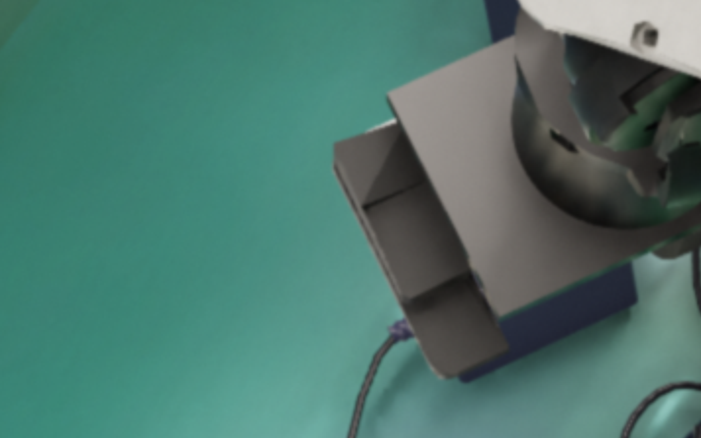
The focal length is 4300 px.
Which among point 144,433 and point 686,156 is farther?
point 144,433

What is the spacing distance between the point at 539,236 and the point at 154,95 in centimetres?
30.8

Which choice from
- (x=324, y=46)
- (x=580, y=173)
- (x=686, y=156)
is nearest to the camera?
(x=686, y=156)

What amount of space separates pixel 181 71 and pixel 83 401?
4.93 inches

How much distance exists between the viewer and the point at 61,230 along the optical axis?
52.89 inches

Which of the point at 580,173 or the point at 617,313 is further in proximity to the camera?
the point at 617,313

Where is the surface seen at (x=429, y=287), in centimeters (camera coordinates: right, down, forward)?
(2.0, 1.8, 110.3)

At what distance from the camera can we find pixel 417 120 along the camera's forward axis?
109.2cm

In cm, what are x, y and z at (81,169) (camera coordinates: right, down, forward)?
(-8.5, -1.5, 135.6)

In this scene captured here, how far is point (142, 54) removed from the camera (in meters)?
1.379

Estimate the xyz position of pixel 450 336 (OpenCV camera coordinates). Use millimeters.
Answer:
(26, 30, 1106)

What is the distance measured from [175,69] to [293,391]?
0.131 metres

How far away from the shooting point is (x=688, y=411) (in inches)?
50.08

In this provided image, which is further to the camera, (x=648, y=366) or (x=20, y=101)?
(x=20, y=101)

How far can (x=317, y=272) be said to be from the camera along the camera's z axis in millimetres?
1320

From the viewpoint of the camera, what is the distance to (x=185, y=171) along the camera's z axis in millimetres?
1349

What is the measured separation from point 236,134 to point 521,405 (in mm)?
140

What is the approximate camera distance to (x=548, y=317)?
127.9 centimetres

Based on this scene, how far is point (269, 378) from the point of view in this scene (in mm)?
1301

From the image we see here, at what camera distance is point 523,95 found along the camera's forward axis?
1.051m

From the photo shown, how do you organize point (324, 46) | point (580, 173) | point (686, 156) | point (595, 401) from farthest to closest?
point (324, 46) > point (595, 401) > point (580, 173) > point (686, 156)

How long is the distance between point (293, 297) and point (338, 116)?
0.068 meters
